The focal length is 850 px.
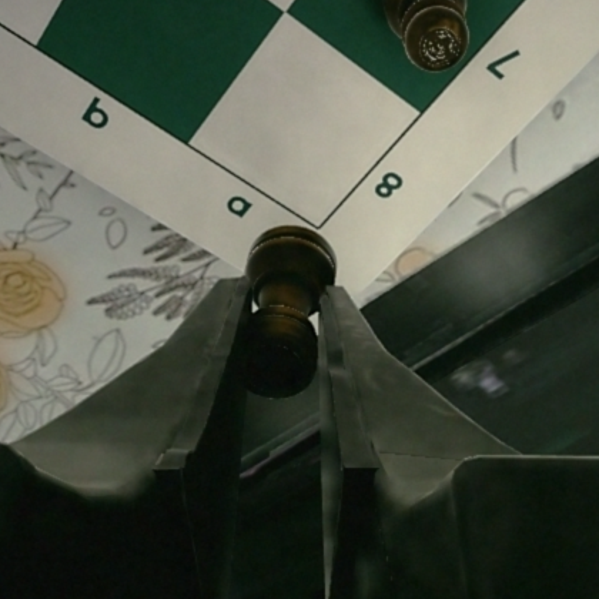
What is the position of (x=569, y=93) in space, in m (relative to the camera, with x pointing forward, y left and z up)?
(0.185, -0.059, 0.045)

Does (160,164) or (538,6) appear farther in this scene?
(160,164)

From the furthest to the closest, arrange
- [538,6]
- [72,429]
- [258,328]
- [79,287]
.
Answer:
[79,287] → [538,6] → [258,328] → [72,429]

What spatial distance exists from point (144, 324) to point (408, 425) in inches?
5.85

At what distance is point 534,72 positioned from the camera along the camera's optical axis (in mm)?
180

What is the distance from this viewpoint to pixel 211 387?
98 mm

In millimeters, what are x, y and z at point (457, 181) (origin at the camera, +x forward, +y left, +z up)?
(196, -36, 27)

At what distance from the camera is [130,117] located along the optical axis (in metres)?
0.188

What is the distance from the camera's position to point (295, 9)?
173mm

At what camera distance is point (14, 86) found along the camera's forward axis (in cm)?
18.4

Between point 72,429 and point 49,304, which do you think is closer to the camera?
point 72,429

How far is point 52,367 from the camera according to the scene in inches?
9.30

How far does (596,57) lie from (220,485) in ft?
0.419

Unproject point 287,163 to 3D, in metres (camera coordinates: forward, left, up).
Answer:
(0.194, 0.003, 0.031)

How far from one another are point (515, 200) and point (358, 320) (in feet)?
0.300

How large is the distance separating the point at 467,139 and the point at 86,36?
0.278 feet

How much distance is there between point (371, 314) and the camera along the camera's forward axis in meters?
0.236

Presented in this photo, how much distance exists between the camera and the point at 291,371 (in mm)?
140

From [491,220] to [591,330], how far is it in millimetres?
43

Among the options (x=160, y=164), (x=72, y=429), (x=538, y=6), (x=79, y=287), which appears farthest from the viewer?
(x=79, y=287)

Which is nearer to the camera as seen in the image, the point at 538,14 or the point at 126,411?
the point at 126,411

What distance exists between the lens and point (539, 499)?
0.036 metres
